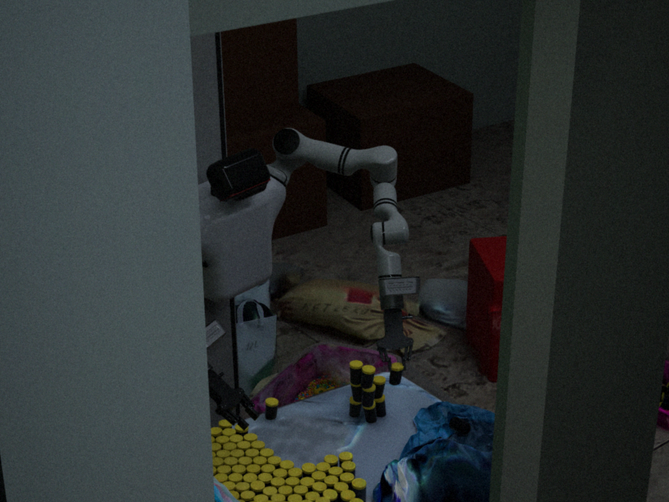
Give me the depth of the spot at column 228, row 200. Answer in m.
=> 3.15
Identify the one closer to the camera: the spot at column 513, row 221 or the spot at column 30, row 77.
=> spot at column 30, row 77
For this image, determine the depth of the spot at column 515, row 149. Answer in m.
=> 2.12
Could you estimate how far the spot at column 36, row 144 is from the camera? Answer in m.
=> 1.35
